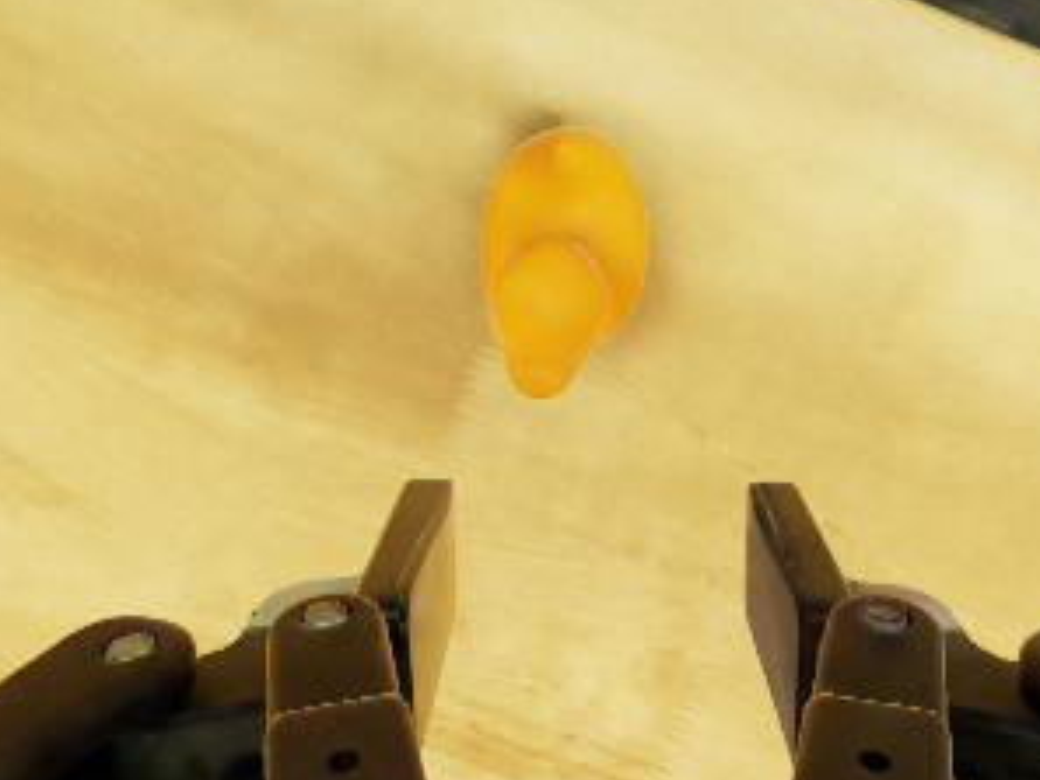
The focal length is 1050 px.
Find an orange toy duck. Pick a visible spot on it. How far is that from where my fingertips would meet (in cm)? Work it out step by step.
Where the fingertips would meet: at (600, 536), depth ≈ 15.8 cm
Orange toy duck: at (544, 194), depth ≈ 21.6 cm
Forward = object depth − fingertip depth = 21.6 − 15.8 = 5.8 cm
Right of the fingertips ≈ -1.1 cm
Down from the fingertips ≈ -5.5 cm
Total distance = √(forward² + right² + down²) = √(5.8² + (-1.1)² + (-5.5)²) = 8.1 cm
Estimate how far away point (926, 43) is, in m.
0.230
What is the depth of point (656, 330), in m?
0.247
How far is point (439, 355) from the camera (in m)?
0.251
